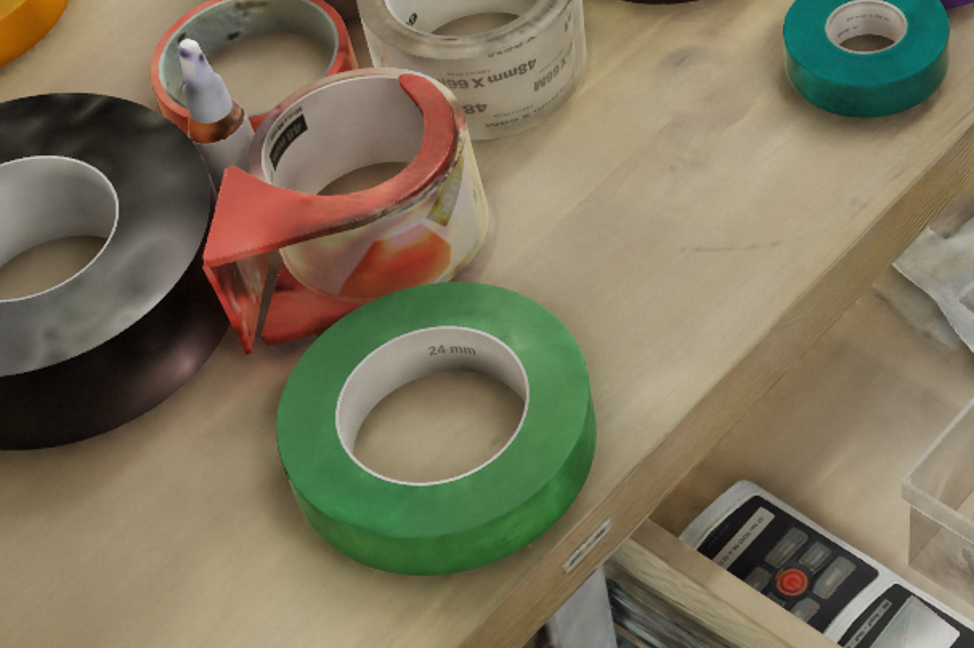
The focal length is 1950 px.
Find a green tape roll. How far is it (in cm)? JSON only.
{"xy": [456, 526], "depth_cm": 70.1}
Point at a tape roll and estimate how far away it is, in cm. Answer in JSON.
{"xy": [377, 222], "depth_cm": 75.7}
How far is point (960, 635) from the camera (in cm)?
82.3
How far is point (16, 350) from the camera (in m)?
0.740
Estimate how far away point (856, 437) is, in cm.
92.7
